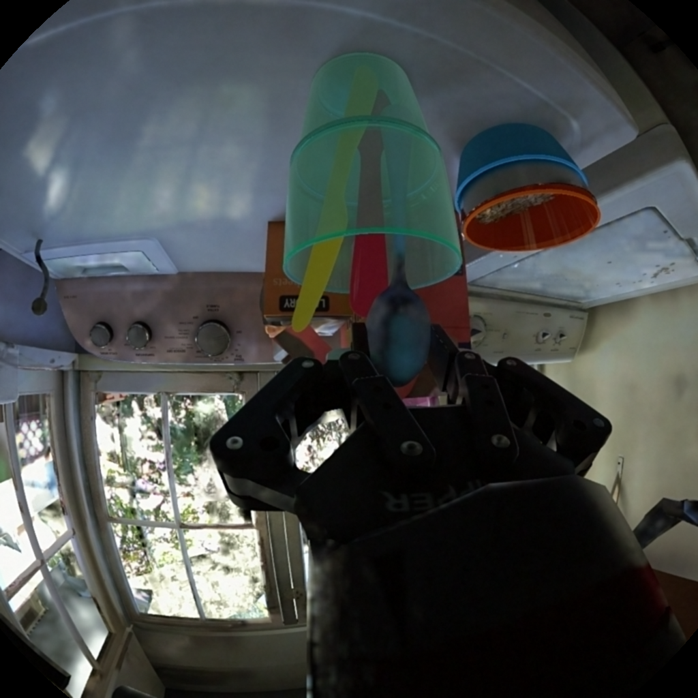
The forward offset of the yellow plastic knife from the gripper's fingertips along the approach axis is one centimetre.
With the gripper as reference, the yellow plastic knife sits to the left.
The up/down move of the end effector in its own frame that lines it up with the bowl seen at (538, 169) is eleven centimetres up.
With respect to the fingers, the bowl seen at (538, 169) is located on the right.
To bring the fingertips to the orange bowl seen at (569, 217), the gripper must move eighteen centimetres right, eight centimetres up and nine centimetres forward.
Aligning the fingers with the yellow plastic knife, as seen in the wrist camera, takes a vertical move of three centimetres up.
